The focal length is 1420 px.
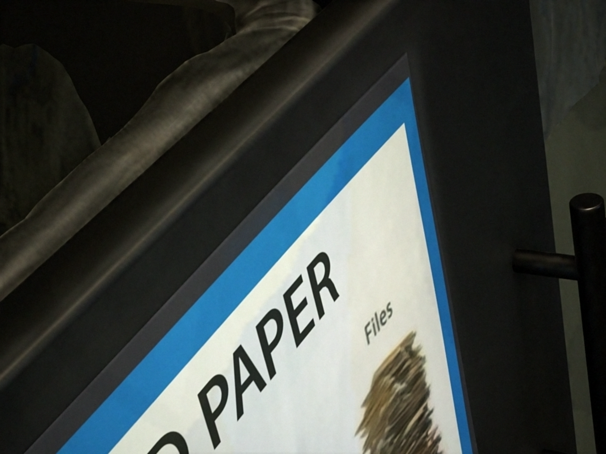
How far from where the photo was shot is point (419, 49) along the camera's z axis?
16.77 inches

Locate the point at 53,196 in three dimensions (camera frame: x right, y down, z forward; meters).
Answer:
(-0.066, -0.008, 0.375)

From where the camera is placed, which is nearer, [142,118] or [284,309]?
[284,309]

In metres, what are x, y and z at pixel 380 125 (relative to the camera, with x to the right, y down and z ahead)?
(0.022, -0.029, 0.408)

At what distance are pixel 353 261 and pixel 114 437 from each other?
112 millimetres

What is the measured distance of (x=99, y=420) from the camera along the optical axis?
1.010 feet

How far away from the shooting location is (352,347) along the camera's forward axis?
0.41 metres

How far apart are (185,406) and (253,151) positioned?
0.212 ft

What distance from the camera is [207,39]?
498 millimetres

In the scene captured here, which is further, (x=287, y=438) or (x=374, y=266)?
(x=374, y=266)

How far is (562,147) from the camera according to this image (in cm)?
72.6

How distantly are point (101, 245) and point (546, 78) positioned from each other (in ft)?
1.16

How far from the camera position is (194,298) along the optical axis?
0.34 meters

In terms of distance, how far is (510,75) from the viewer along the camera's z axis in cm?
49.1

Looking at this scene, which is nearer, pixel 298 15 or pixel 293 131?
pixel 293 131

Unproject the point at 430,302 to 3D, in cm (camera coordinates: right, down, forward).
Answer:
(4.0, 2.4, 45.1)

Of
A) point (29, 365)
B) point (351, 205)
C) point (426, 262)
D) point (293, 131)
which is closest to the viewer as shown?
point (29, 365)

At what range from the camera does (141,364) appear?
0.32m

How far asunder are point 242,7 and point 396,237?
4.26 inches

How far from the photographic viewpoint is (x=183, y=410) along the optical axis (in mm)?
337

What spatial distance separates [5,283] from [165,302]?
0.05 metres

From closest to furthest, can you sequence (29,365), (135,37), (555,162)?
(29,365) < (135,37) < (555,162)

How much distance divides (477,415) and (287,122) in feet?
0.59
